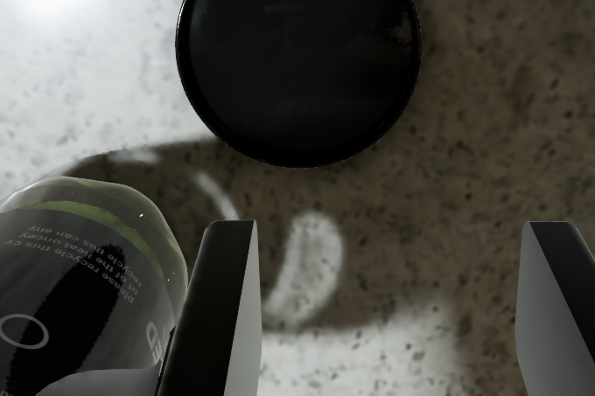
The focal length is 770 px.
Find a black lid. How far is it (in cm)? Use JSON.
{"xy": [316, 24], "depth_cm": 24.1}
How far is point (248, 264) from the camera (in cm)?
9.0
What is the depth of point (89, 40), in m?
0.245
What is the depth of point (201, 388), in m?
0.069
